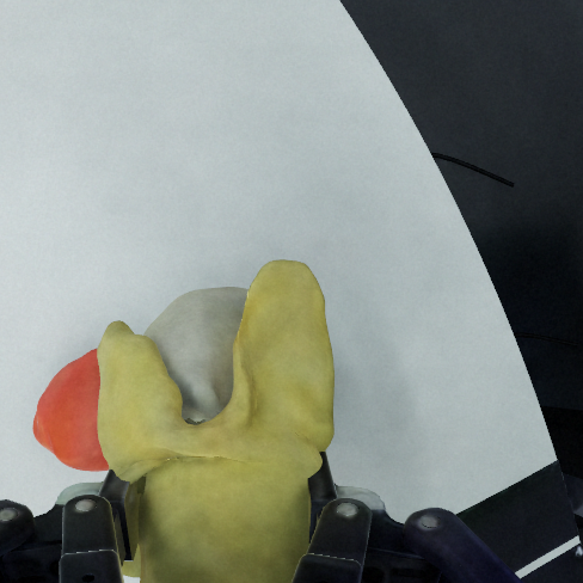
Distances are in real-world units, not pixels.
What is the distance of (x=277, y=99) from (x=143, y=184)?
8.1 centimetres

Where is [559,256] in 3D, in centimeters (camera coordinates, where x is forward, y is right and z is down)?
(111.1, 61.7, -9.1)

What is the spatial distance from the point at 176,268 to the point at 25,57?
15.7 cm

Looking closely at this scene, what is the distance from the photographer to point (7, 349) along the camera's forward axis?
231 millimetres

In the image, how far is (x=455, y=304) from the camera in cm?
25.2

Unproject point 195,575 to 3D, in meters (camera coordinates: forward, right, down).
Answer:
(0.111, -0.022, 0.067)

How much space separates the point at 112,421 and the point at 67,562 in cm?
5.1

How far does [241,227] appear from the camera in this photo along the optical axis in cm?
24.9

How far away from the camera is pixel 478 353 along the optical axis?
0.25 metres

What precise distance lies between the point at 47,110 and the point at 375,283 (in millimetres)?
194

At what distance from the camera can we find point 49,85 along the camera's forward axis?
0.830 ft

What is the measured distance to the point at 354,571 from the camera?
8.6 centimetres

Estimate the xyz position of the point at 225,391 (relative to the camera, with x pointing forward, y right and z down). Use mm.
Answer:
(142, -18, 27)

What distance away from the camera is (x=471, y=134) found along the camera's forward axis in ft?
3.72

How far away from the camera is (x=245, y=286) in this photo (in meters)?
0.24

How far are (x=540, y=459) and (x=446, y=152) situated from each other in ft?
3.24

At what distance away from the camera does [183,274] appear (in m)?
0.24
